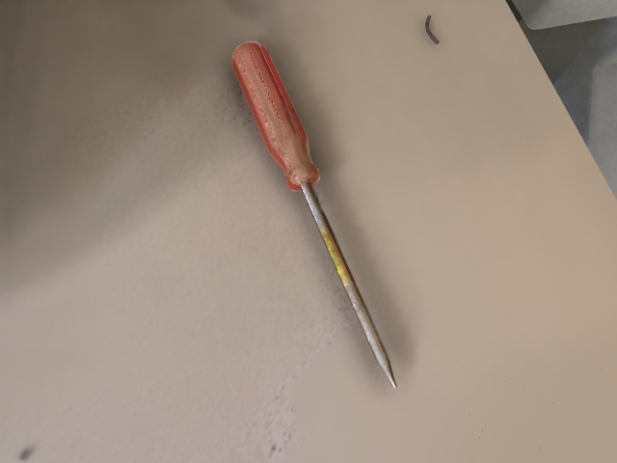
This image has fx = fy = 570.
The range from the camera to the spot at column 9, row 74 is 10.1 inches.
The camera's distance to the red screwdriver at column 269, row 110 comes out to 9.8 inches.
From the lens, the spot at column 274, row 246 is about 9.5 inches away.
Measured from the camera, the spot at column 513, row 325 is 9.5 inches away.
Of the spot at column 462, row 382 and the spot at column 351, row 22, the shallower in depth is the spot at column 462, row 382.
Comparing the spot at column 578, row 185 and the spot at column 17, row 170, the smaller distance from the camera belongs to the spot at column 17, row 170.
